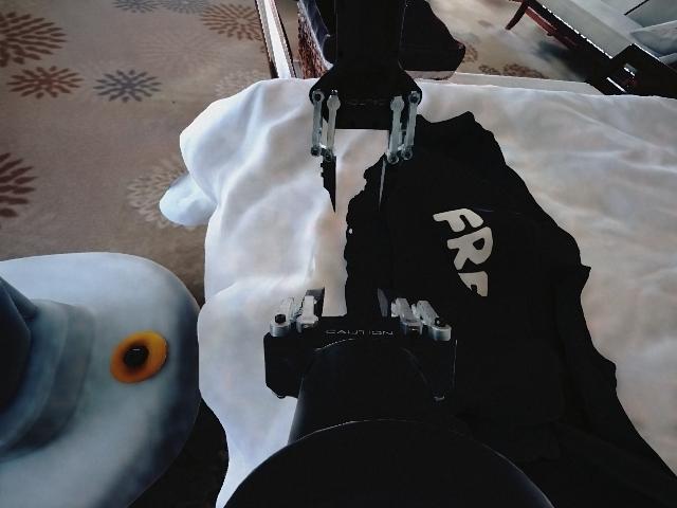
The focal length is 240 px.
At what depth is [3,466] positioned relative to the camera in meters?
0.383

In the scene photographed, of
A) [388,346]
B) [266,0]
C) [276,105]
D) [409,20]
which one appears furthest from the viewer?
[409,20]

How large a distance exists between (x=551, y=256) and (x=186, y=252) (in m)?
0.997

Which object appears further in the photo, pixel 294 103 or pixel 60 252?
pixel 60 252

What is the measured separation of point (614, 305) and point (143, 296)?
0.821 meters

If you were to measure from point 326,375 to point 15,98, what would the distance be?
1.883 meters

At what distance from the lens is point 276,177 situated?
1.113 ft

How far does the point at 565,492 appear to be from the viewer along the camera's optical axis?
0.204 meters

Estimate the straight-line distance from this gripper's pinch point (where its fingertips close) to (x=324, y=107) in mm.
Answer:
163

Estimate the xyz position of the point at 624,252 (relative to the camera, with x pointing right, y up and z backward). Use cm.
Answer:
(44.6, 0.2, -38.1)

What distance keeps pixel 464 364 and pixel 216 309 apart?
9.56 inches

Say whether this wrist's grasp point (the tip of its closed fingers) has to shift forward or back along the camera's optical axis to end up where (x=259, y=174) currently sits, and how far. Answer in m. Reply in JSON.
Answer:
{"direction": "forward", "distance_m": 0.095}

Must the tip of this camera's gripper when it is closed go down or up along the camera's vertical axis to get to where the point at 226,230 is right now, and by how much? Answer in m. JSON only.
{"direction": "up", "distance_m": 0.067}

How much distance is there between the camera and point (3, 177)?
895mm

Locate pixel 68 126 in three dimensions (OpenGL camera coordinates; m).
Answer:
(-1.170, 0.552, -1.056)

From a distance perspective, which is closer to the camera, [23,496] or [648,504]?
[648,504]

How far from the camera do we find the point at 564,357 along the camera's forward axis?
0.267 metres

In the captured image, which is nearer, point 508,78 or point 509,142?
point 509,142

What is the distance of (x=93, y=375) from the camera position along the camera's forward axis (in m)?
0.457

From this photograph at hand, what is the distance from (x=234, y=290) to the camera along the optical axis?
25.3 cm

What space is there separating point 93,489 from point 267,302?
0.493 metres

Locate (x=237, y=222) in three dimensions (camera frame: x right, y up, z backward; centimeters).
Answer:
(-13.8, 4.3, -33.3)

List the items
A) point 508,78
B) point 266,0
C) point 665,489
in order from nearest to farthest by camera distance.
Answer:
point 665,489 < point 266,0 < point 508,78

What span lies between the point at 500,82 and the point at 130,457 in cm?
160.3

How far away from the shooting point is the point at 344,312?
263mm

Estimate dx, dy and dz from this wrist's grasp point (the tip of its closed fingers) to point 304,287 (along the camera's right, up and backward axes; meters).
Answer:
(-0.048, -0.001, -0.026)

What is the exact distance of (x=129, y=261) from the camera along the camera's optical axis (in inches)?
22.93
